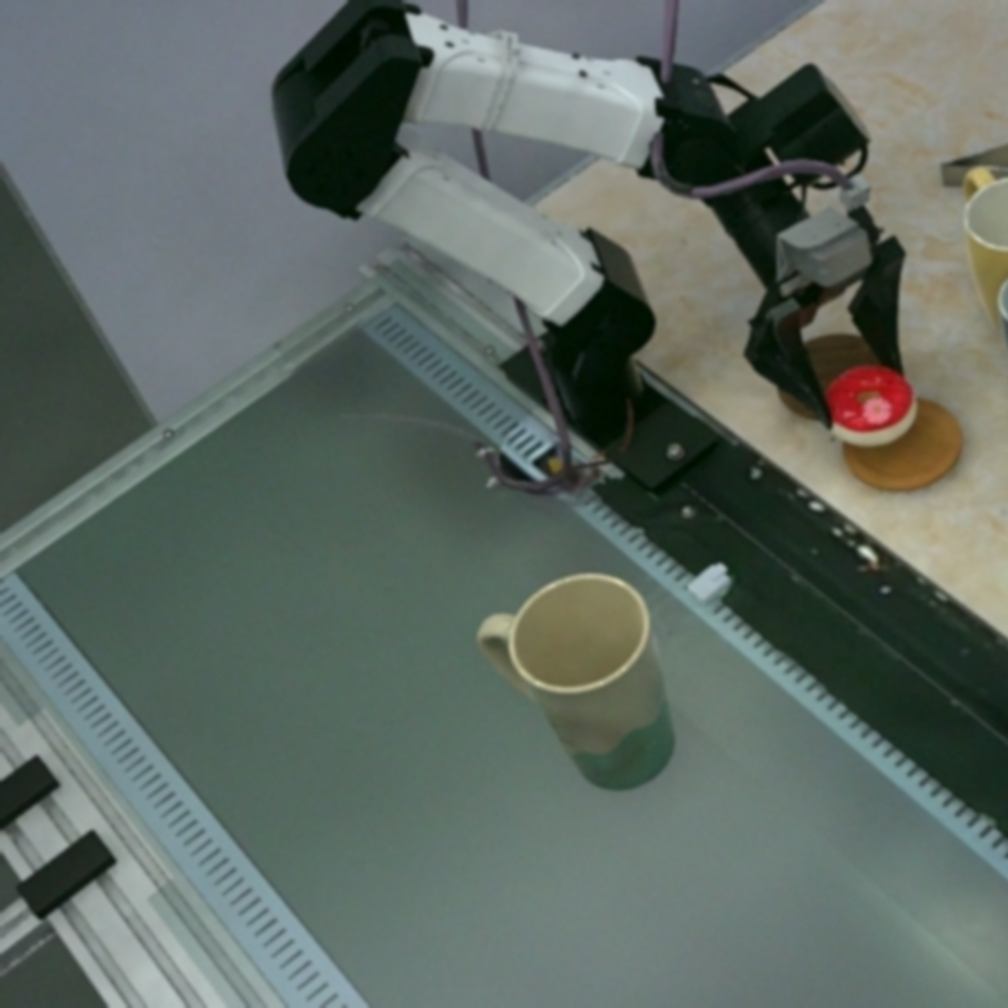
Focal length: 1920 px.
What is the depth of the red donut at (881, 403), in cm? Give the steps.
Real size: about 6.1 cm
Edges: (831, 412), (914, 398)
Size in pixels = sqrt((914 - 831)^2 + (412 - 398)^2) = 84 px
Depth = focal length * real size / size in pixels = 1920 * 6.1 / 84 = 139.4 cm
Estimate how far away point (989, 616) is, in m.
1.335
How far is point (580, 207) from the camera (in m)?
1.697
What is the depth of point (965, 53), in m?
1.730
